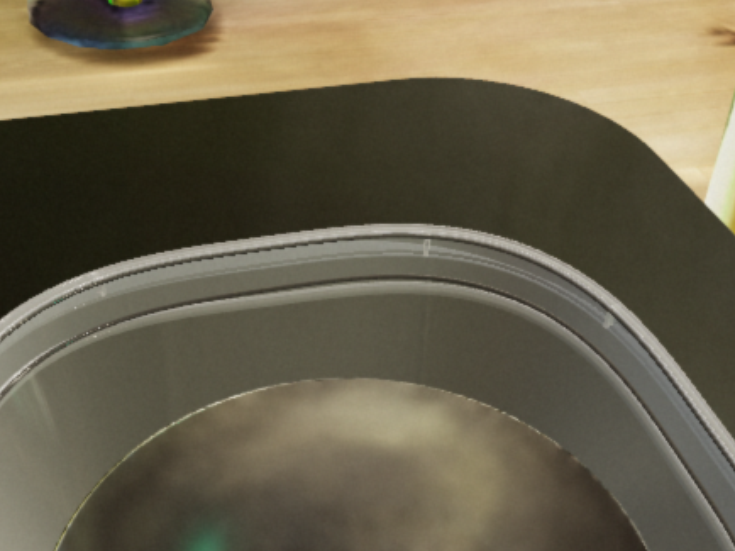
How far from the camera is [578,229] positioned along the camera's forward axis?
1.439ft

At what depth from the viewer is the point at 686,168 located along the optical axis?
188.0 cm

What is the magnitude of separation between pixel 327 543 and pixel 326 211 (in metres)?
0.179

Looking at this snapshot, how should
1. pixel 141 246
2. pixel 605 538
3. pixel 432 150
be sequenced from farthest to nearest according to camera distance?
pixel 432 150 > pixel 141 246 > pixel 605 538

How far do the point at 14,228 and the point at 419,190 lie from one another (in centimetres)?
15.2

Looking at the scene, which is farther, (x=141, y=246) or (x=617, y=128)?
(x=617, y=128)

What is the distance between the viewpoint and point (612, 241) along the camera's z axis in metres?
0.434

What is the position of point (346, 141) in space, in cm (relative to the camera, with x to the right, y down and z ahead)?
(-0.9, -5.6, 48.0)

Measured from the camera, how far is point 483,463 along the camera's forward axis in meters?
0.275

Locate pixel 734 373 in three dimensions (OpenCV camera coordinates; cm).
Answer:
(12.1, 3.2, 37.7)

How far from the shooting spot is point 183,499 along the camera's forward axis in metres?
0.269

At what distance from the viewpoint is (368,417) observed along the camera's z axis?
27.9 cm

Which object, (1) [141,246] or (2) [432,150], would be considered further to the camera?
(2) [432,150]

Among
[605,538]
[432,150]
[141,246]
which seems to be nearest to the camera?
[605,538]

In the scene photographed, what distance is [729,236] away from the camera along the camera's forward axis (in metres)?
0.440

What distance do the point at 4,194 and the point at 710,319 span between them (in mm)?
262

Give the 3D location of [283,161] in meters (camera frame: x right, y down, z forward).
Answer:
(-0.034, -0.046, 0.465)

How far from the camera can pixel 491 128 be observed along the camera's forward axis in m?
0.496

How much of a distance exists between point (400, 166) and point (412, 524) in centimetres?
21.1

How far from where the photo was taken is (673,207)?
17.89 inches

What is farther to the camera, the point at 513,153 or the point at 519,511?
the point at 513,153

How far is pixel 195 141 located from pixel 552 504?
260 mm

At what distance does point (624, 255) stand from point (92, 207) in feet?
0.651
